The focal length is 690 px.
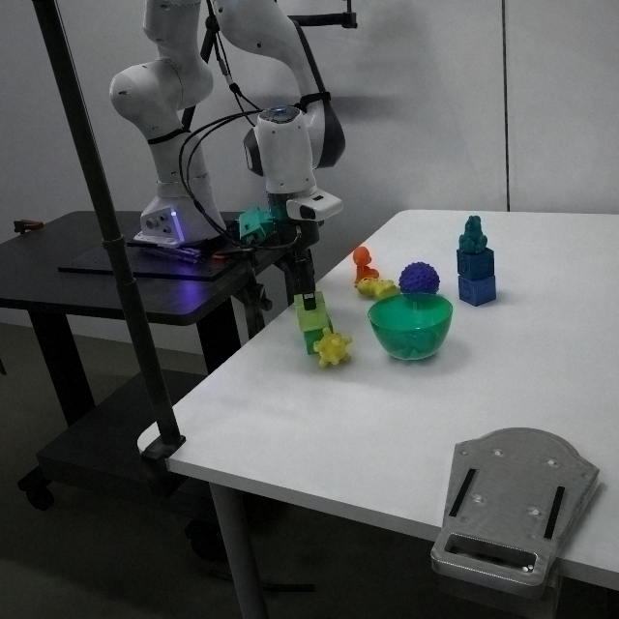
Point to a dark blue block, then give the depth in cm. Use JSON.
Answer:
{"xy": [478, 270], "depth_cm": 136.2}

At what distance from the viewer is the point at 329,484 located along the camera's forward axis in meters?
0.954

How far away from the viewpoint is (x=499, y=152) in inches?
71.75

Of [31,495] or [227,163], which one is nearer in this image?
[31,495]

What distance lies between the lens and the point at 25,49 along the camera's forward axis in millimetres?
2486

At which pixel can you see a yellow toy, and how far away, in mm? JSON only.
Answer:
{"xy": [333, 343], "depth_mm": 1222}

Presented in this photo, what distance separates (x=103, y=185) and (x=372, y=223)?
129.4 centimetres

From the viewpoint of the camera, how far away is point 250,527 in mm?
1813

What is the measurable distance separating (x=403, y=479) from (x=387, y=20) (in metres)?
1.326

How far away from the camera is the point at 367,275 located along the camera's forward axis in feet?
5.146

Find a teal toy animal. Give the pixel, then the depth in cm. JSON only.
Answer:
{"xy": [470, 244], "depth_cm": 134.0}

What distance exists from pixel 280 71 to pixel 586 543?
1626mm

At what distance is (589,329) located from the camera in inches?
48.82

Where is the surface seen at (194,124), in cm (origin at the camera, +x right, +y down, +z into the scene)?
(-37.9, -61.2, 226.6)

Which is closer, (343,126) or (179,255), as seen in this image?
(179,255)

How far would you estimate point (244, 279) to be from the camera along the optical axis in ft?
4.756

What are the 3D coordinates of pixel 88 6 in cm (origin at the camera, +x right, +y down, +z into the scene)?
(-73.0, -100.1, 226.4)

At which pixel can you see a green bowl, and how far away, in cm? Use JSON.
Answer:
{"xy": [416, 332], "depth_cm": 115.9}

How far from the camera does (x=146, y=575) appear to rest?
1.708 metres

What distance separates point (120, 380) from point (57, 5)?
1.352 m

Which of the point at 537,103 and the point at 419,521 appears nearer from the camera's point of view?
the point at 419,521
